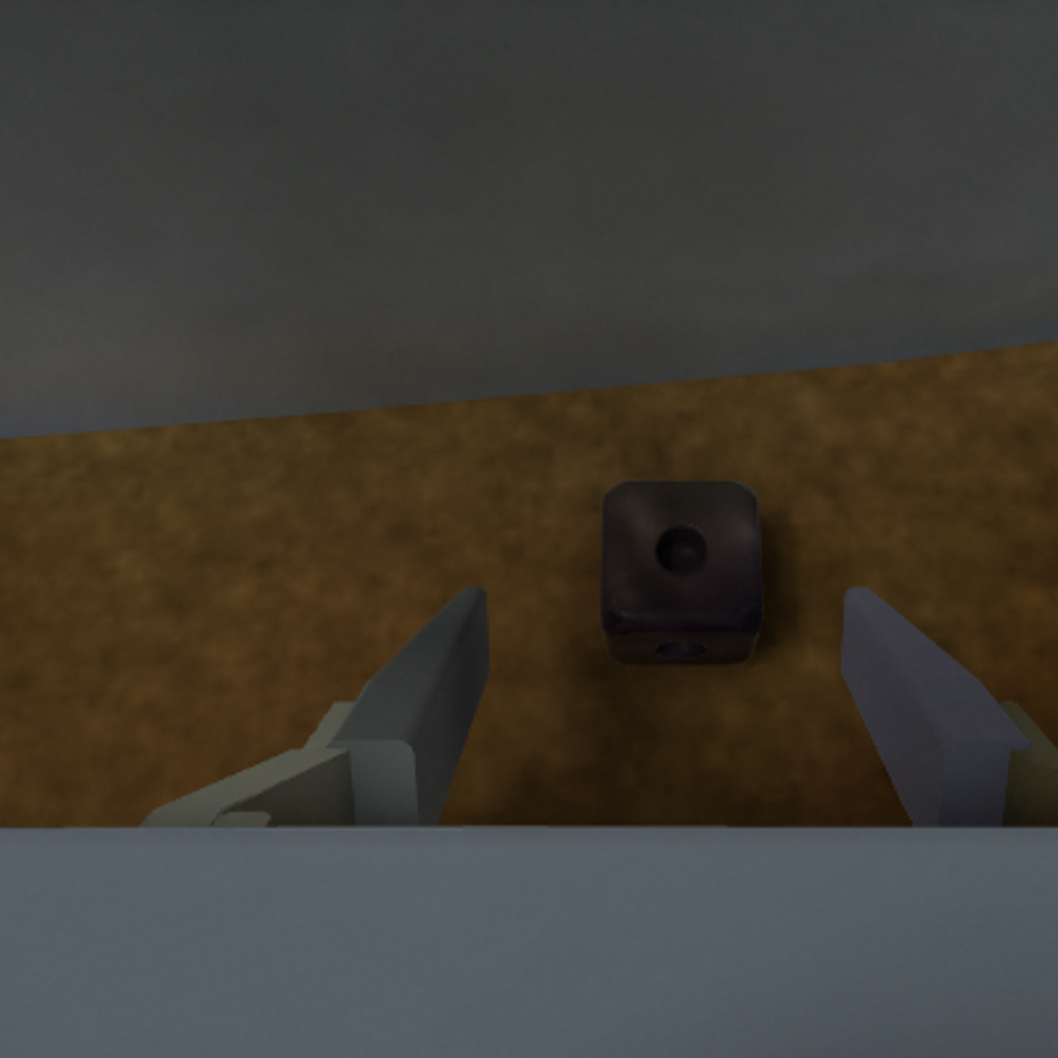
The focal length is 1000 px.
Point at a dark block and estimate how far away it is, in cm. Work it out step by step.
Pixel: (681, 562)
Endpoints: (600, 573), (761, 573)
Size in the image = 761 − 600 = 161 px
Real size ≈ 3.5 cm
Distance = focal length × real size / size in the image = 1000 × 3.5 / 161 = 21.7 cm
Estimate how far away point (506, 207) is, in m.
0.20
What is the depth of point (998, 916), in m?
0.08
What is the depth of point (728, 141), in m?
0.19
